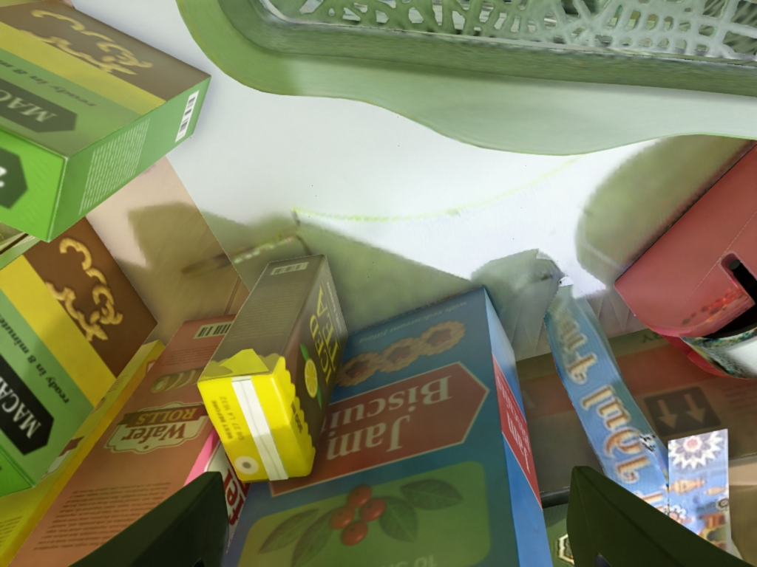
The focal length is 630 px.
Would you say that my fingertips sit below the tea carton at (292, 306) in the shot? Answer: Yes
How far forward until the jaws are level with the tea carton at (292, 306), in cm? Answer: Roughly 21.0 cm
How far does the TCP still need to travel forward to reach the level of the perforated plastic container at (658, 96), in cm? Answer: Roughly 7.6 cm
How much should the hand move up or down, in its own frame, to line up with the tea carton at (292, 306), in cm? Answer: Down: 6.0 cm
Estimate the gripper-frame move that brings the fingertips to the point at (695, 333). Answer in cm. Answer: Right: 14.8 cm, then down: 6.0 cm, then forward: 18.1 cm
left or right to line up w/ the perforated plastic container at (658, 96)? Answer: Right
